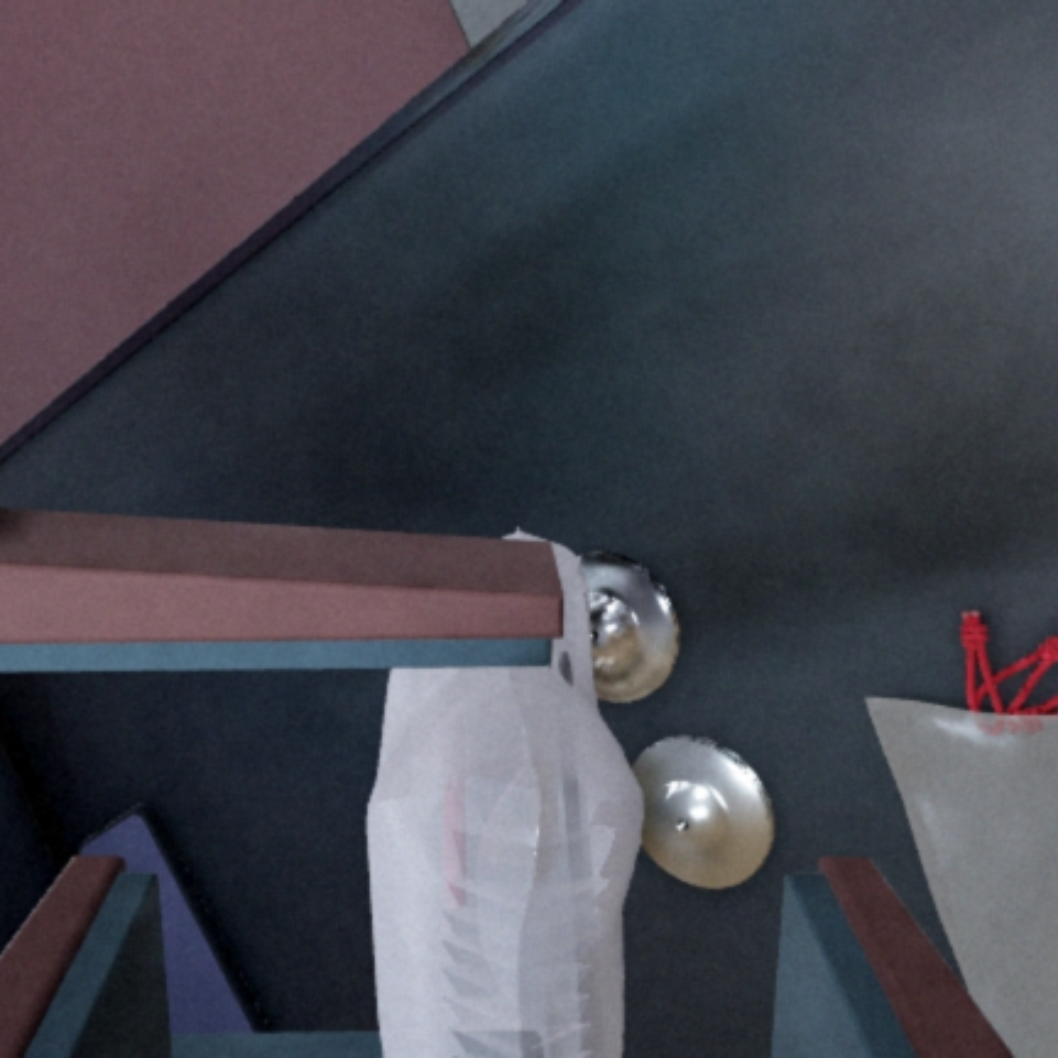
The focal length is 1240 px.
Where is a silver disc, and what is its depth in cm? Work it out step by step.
Position in the image: (728, 799)
Endpoints: (693, 739), (712, 888)
Span in the image = sqrt((712 - 693)^2 + (888 - 739)^2) = 150 px
Physical span: about 5.3 cm
Distance from the camera = focal length * physical span / span in the image = 1240 * 5.3 / 150 = 43.8 cm
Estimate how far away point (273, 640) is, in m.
0.119
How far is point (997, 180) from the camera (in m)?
0.326
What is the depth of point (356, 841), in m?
0.523
